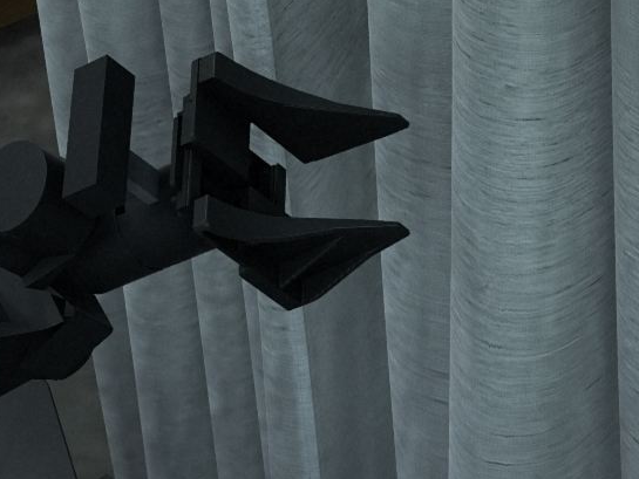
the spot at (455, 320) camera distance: 1.50 meters
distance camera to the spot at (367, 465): 2.18 meters
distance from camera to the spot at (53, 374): 1.44 meters
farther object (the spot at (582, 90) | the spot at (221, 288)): the spot at (221, 288)
